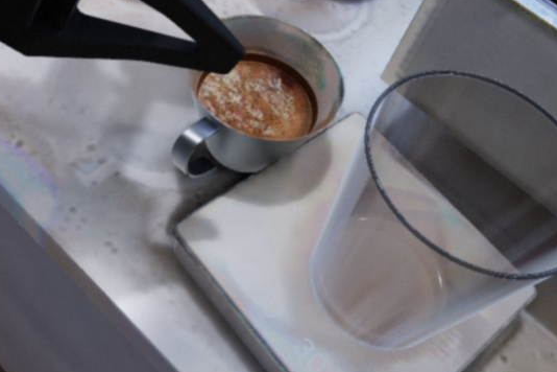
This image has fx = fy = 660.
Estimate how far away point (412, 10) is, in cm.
42.2
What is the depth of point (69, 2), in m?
0.223
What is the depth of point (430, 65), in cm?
30.1
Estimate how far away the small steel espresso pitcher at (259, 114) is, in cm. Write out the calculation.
Real size ≈ 7.5 cm
Edges: (249, 172), (276, 18)
Apparent size = √((276 − 249)² + (172 − 18)²) = 156 px
Depth = focal length × real size / apparent size = 660 × 7.5 / 156 = 31.7 cm
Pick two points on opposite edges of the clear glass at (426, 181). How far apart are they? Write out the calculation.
Real size ≈ 7.6 cm
Edges: (382, 92), (490, 307)
Apparent size = √((490 − 382)² + (307 − 92)²) = 241 px
